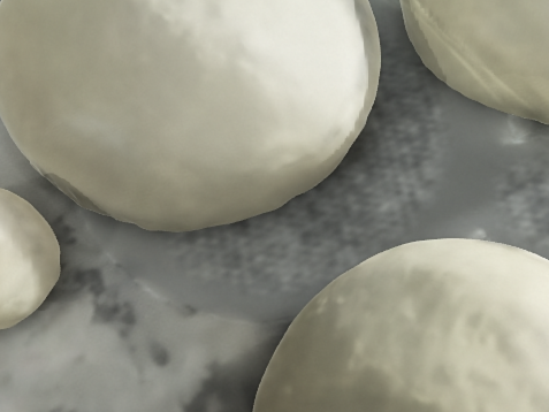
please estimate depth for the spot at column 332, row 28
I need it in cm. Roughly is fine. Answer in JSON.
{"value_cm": 41}
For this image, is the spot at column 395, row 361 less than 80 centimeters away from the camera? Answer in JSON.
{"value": true}
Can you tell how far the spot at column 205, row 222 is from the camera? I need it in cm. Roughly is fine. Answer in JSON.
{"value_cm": 41}
